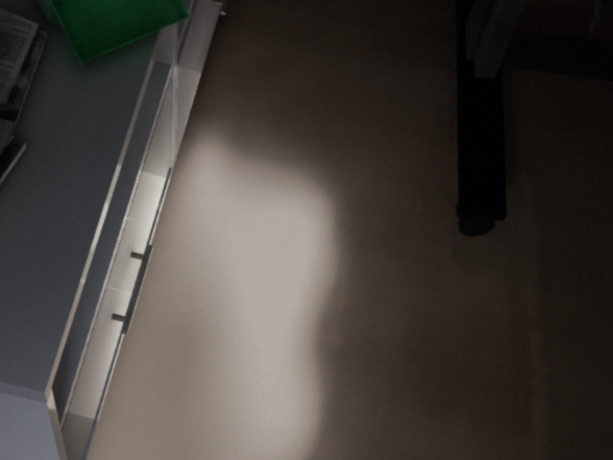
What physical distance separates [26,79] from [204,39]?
1.961ft

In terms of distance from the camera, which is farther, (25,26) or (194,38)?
(194,38)

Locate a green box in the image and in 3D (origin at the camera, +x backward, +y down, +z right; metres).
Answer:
[111,5], at (-1.600, -0.263, -0.230)

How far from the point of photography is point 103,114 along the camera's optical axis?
158.3cm

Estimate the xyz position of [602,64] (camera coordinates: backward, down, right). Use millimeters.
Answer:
(-2321, -283, 504)

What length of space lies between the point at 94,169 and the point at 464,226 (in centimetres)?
82.7

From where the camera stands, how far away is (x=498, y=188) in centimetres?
218.5

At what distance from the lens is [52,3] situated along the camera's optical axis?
156.6 cm

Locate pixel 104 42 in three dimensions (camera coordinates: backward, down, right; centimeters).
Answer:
(-159.6, -22.0, -23.6)

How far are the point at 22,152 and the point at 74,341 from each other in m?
0.257

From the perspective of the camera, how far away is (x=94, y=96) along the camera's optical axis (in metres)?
1.592

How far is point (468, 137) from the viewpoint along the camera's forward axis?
7.292 feet

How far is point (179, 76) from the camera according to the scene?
194.0 centimetres

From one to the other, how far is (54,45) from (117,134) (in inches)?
5.55

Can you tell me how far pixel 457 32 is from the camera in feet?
7.618

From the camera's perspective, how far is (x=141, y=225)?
1.939 metres
